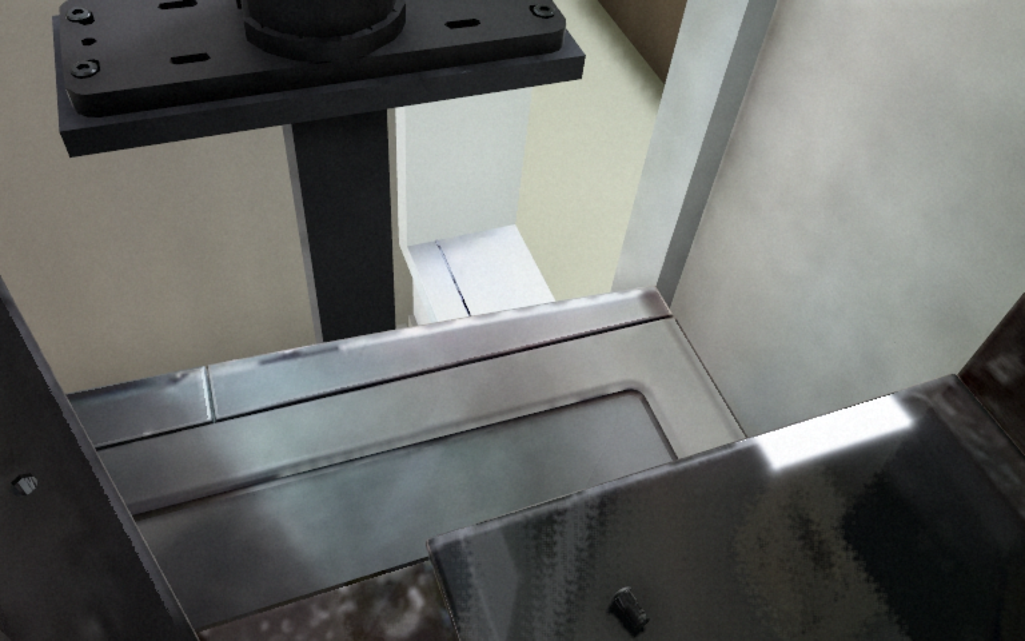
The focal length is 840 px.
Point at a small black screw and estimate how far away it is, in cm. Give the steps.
Position in the image: (630, 602)
Edges: (618, 590), (646, 623)
Size in pixels = sqrt((646 - 618)^2 + (623 - 590)^2) = 43 px
Real size: about 1.0 cm
Depth = focal length * real size / size in pixels = 840 * 1.0 / 43 = 19.5 cm
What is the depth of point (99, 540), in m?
0.079
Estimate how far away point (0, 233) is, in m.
0.964
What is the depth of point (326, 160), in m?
0.381
